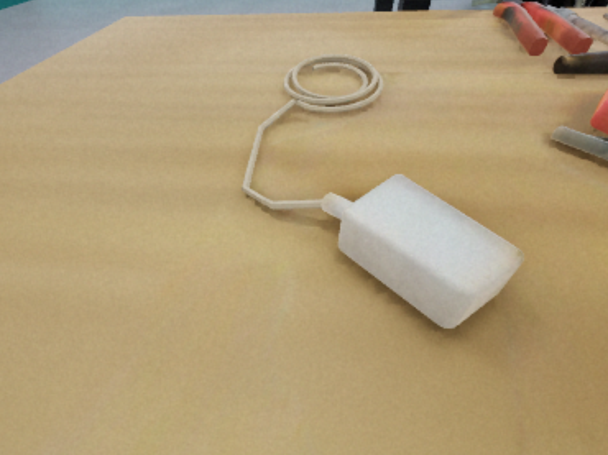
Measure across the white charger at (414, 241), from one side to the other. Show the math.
Physical size ≈ 4.4 cm
Opposite edges: (382, 283), (444, 202)
Size in the image = sqrt((444 - 382)^2 + (283 - 202)^2) = 102 px
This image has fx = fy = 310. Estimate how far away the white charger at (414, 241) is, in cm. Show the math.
Depth = focal length * physical size / size in the image = 310 * 4.4 / 102 = 13.4 cm
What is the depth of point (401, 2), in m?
0.624
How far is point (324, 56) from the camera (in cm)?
30.4
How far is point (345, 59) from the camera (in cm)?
31.0
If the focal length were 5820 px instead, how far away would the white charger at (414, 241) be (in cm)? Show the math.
Depth = focal length * physical size / size in the image = 5820 * 4.4 / 102 = 251.1 cm
